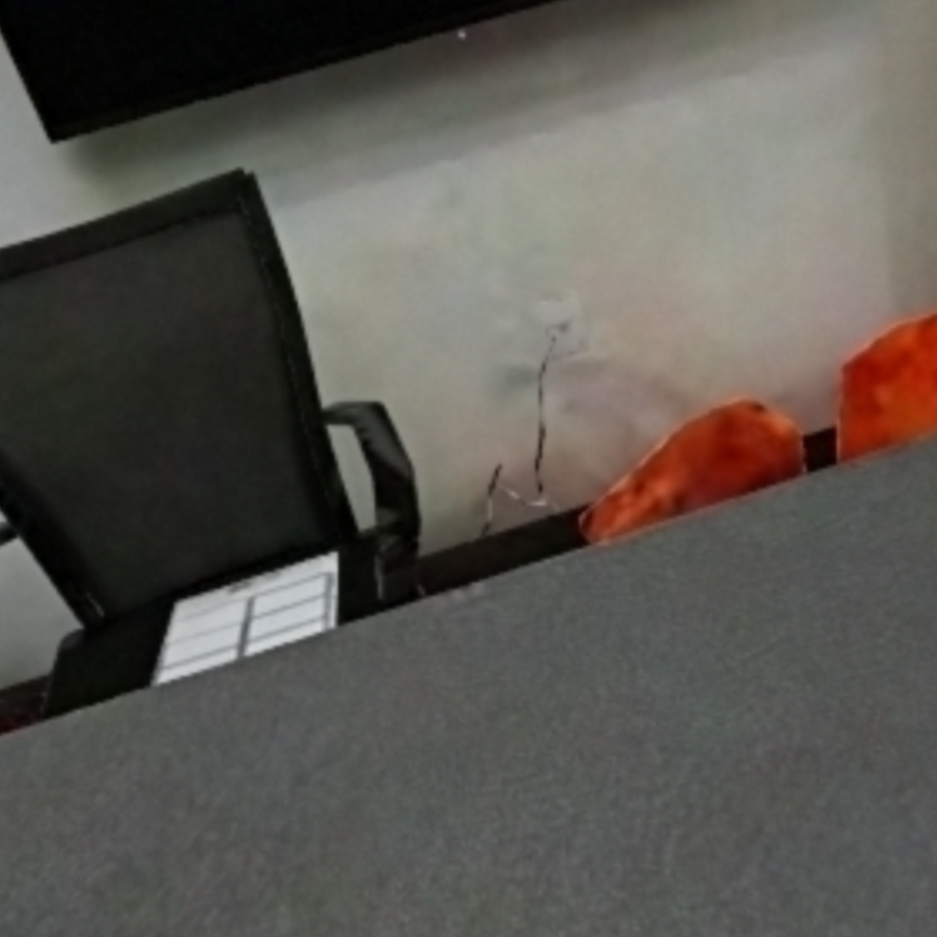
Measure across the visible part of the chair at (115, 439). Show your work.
Real size ~ 49.6 cm
Edges: (50, 234), (170, 611)
Size in pixels = sqrt((170 - 50)**2 + (611 - 234)**2) = 396 px
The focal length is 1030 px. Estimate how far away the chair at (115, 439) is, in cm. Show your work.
Depth = focal length * real size / size in pixels = 1030 * 49.6 / 396 = 129.0 cm
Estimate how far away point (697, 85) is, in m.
1.733
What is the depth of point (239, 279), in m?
1.279
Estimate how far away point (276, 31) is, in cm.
146.2
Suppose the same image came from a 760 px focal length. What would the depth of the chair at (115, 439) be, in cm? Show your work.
Depth = focal length * real size / size in pixels = 760 * 49.6 / 396 = 95.2 cm
